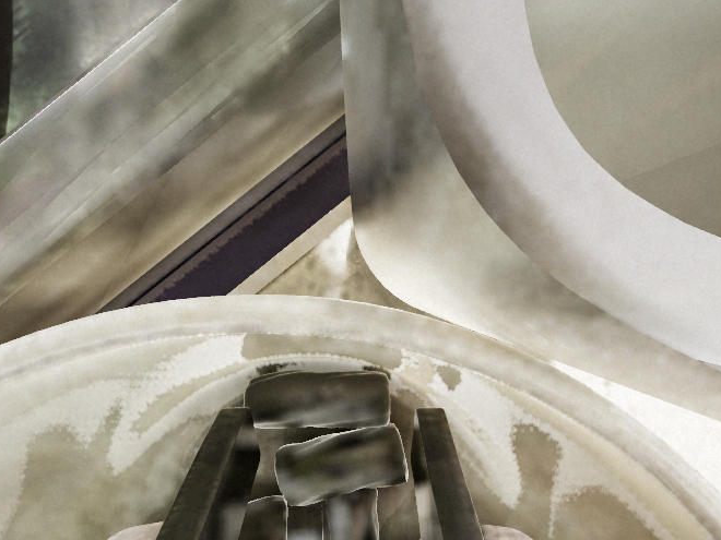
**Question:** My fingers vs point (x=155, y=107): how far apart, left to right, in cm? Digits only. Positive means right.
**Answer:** -2.9

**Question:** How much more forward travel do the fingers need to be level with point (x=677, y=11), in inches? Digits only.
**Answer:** 0.7

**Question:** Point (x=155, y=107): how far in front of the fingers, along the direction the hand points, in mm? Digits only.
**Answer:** 5

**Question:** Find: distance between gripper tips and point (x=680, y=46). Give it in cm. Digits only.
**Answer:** 11.0

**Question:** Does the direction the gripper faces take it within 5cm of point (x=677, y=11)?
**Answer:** No

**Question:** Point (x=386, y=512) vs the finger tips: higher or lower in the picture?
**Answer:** Lower

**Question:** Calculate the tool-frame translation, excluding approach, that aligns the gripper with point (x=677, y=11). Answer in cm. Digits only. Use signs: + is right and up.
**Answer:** (6.5, 9.0)

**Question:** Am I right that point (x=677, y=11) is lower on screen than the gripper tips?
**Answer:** No

